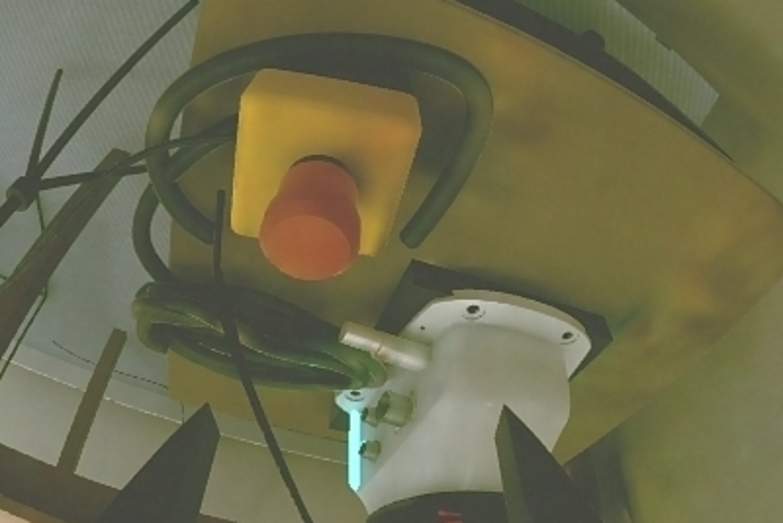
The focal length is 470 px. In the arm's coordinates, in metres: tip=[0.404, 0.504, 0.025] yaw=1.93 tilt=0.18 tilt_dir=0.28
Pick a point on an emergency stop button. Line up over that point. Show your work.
Emergency stop button: pixel (306, 185)
Going straight down, the gripper lands at: (362, 207)
Gap right in the picture ≈ -0.018 m
Gap up in the picture ≈ 0.030 m
Picture right, in the arm's axes = (cos(yaw), sin(yaw)) = (cos(1.93), sin(1.93)) = (-0.352, 0.936)
Picture up, in the arm's axes = (-sin(yaw), cos(yaw)) = (-0.936, -0.352)
Move = gap right × picture right + gap up × picture up = -0.018 × (-0.352, 0.936) + 0.030 × (-0.936, -0.352) = (-0.022, -0.027) m
New position = tip + move = (0.404, 0.504) + (-0.022, -0.027) = (0.382, 0.477) m
Length of the move = √((-0.022)² + (-0.027)²) = 0.035 m
Lined up before the move (within 0.02 m)? 0.035 ≥ 0.02, so no
